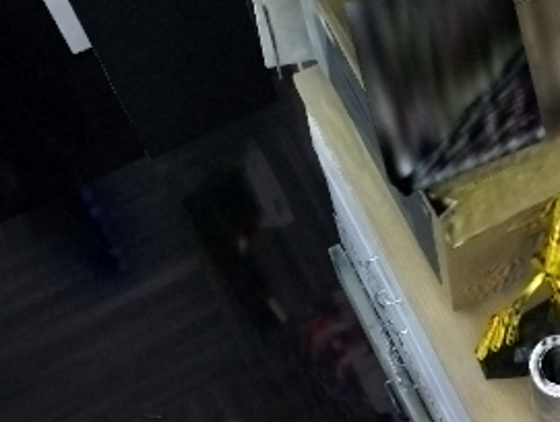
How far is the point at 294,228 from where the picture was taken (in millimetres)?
3276

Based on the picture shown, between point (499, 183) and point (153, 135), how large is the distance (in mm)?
1651

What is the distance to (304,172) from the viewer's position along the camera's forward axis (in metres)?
3.352

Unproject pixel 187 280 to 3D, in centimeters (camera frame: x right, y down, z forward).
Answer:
(-23.2, 17.3, 326.1)

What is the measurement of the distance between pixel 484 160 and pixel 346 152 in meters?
0.489

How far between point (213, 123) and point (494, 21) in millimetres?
1525

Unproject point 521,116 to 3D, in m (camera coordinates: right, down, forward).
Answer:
(0.364, -0.141, 1.911)

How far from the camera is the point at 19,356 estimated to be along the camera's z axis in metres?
3.244

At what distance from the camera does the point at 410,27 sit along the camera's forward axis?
6.662 feet

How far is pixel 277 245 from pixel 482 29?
4.435ft

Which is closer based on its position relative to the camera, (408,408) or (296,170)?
(408,408)

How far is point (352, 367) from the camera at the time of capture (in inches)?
120.56

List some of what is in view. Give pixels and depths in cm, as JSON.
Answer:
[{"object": "large box", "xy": [478, 220], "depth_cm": 184.5}, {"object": "dark rectangular panel", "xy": [478, 112], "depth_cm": 192.9}]

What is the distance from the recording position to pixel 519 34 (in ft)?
6.515

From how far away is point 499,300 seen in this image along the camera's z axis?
2.139 meters

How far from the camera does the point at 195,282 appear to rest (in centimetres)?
325.3
